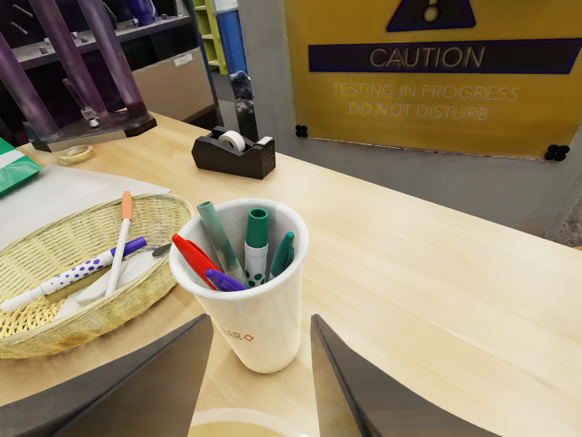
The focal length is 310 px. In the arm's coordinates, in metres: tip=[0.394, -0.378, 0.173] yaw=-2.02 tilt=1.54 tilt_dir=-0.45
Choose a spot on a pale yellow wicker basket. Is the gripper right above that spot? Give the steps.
Pale yellow wicker basket: at (32, 343)
Spot straight below the gripper: below the image
Error right in the image: about -0.214 m
Error up in the image: about 0.066 m
Image right, in the arm's axes = (cos(yaw), sin(yaw)) = (cos(-2.02), sin(-2.02)) = (-0.434, -0.901)
Image up, in the arm's axes = (-sin(yaw), cos(yaw)) = (0.901, -0.434)
Move = error right * image right + error up * image up = -0.214 * (-0.434, -0.901) + 0.066 * (0.901, -0.434) = (0.152, 0.164) m
Goal = tip + move = (0.394, -0.378) + (0.152, 0.164) = (0.546, -0.214) m
Length of the move = sqrt(0.152^2 + 0.164^2) = 0.224 m
Lined up (within 0.02 m)? 0.224 >= 0.02, so no
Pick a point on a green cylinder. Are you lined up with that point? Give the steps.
Green cylinder: at (228, 254)
Spot straight below the gripper: below the image
Error right in the image: about -0.040 m
Error up in the image: about 0.095 m
Image right, in the arm's axes = (cos(yaw), sin(yaw)) = (cos(-2.02), sin(-2.02)) = (-0.434, -0.901)
Image up, in the arm's axes = (-sin(yaw), cos(yaw)) = (0.901, -0.434)
Move = error right * image right + error up * image up = -0.040 * (-0.434, -0.901) + 0.095 * (0.901, -0.434) = (0.103, -0.005) m
Goal = tip + move = (0.394, -0.378) + (0.103, -0.005) = (0.497, -0.383) m
Length of the move = sqrt(0.103^2 + (-0.005)^2) = 0.103 m
Lined up (within 0.02 m)? 0.103 >= 0.02, so no
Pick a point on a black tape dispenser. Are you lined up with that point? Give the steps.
Black tape dispenser: at (243, 156)
Spot straight below the gripper: below the image
Error right in the image: about -0.074 m
Error up in the image: about 0.373 m
Image right, in the arm's axes = (cos(yaw), sin(yaw)) = (cos(-2.02), sin(-2.02)) = (-0.434, -0.901)
Image up, in the arm's axes = (-sin(yaw), cos(yaw)) = (0.901, -0.434)
Move = error right * image right + error up * image up = -0.074 * (-0.434, -0.901) + 0.373 * (0.901, -0.434) = (0.368, -0.095) m
Goal = tip + move = (0.394, -0.378) + (0.368, -0.095) = (0.762, -0.473) m
Length of the move = sqrt(0.368^2 + (-0.095)^2) = 0.380 m
Lined up (within 0.02 m)? 0.380 >= 0.02, so no
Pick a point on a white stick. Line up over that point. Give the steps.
White stick: at (115, 268)
Spot straight below the gripper: below the image
Error right in the image: about -0.187 m
Error up in the image: about 0.154 m
Image right, in the arm's axes = (cos(yaw), sin(yaw)) = (cos(-2.02), sin(-2.02)) = (-0.434, -0.901)
Image up, in the arm's axes = (-sin(yaw), cos(yaw)) = (0.901, -0.434)
Move = error right * image right + error up * image up = -0.187 * (-0.434, -0.901) + 0.154 * (0.901, -0.434) = (0.220, 0.102) m
Goal = tip + move = (0.394, -0.378) + (0.220, 0.102) = (0.614, -0.276) m
Length of the move = sqrt(0.220^2 + 0.102^2) = 0.242 m
Lined up already (within 0.02 m)? 0.242 >= 0.02, so no
